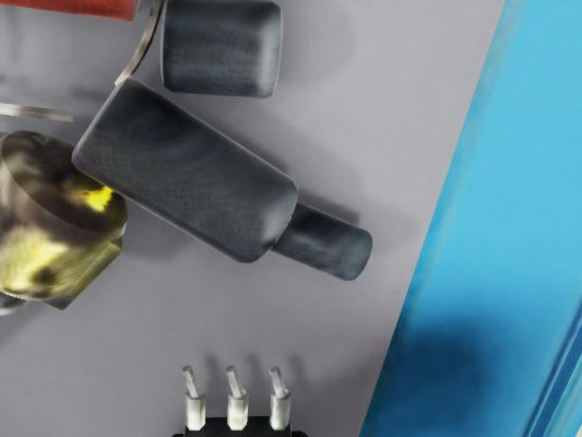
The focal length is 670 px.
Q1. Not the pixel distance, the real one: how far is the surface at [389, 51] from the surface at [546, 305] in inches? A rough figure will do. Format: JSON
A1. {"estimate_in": 2}

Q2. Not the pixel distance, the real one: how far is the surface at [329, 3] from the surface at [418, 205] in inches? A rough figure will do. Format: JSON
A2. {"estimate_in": 1}

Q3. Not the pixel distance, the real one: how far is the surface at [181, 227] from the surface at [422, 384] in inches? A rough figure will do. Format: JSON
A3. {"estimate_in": 2}

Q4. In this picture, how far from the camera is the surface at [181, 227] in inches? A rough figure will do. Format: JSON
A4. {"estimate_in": 3}

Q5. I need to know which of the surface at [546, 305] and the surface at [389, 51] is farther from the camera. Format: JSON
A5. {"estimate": "surface at [546, 305]"}

